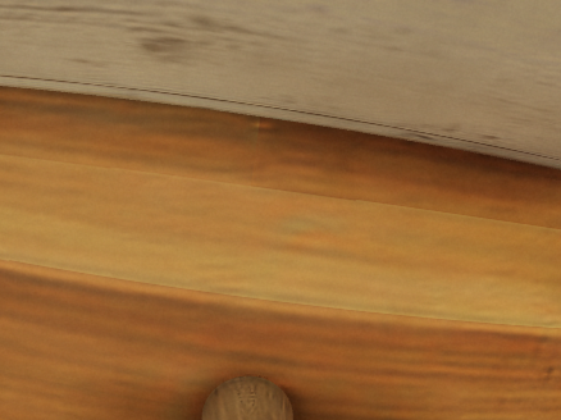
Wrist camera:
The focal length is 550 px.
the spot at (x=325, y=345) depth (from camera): 14 cm
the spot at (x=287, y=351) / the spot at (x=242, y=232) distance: 3 cm
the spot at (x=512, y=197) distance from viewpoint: 14 cm
